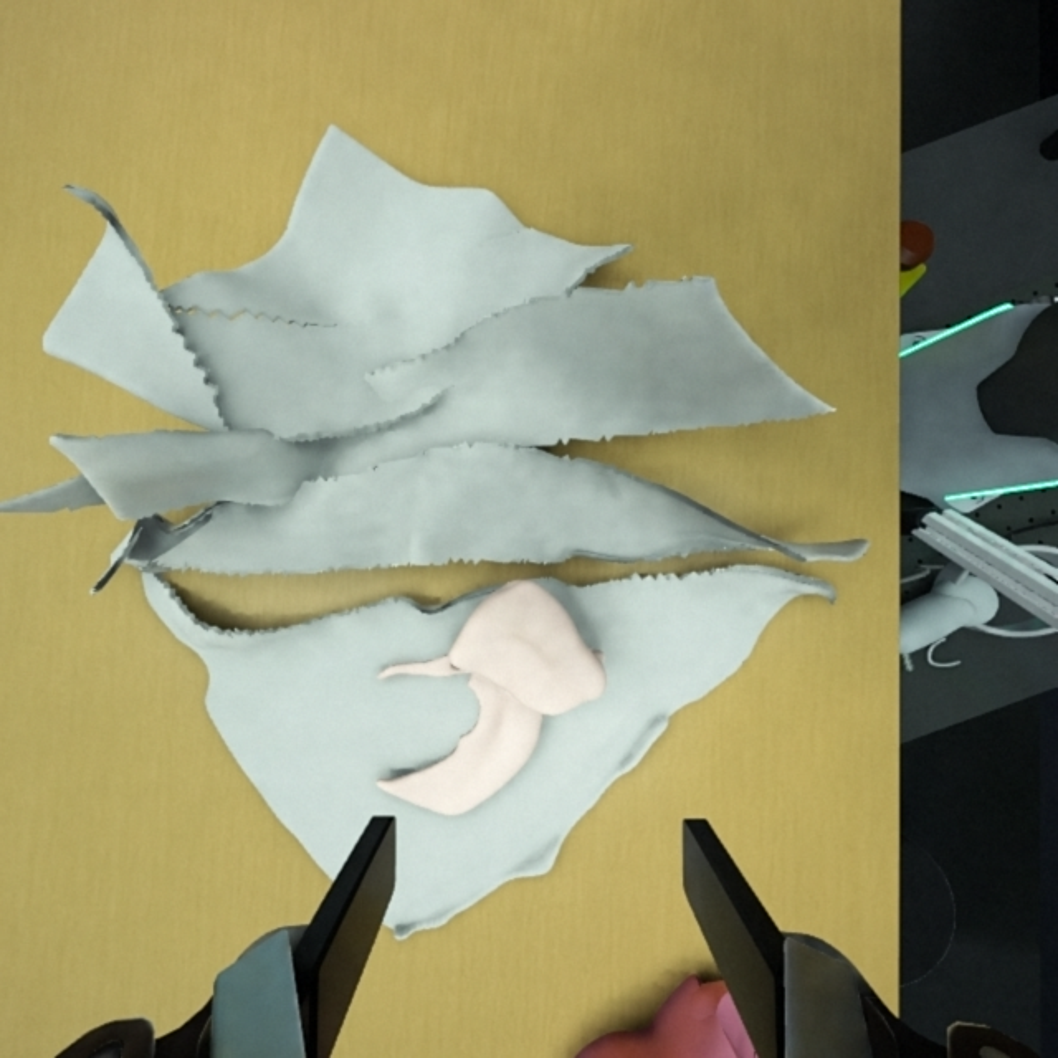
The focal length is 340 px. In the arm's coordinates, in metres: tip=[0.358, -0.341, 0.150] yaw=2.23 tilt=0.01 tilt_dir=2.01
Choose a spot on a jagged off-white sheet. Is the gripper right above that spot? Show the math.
Jagged off-white sheet: at (349, 428)
Going straight down, the gripper lands at: (533, 695)
Offset right in the image ≈ -0.118 m
Offset up in the image ≈ 0.164 m
Image right, in the arm's axes = (cos(yaw), sin(yaw)) = (cos(2.23), sin(2.23)) = (-0.612, 0.790)
Image up, in the arm's axes = (-sin(yaw), cos(yaw)) = (-0.790, -0.612)
Move = offset right × image right + offset up × image up = -0.118 × (-0.612, 0.790) + 0.164 × (-0.790, -0.612) = (-0.057, -0.194) m
New position = tip + move = (0.358, -0.341) + (-0.057, -0.194) = (0.301, -0.535) m
Distance to move = √((-0.057)² + (-0.194)²) = 0.202 m
Lined up (within 0.02 m)? 0.202 ≥ 0.02, so no
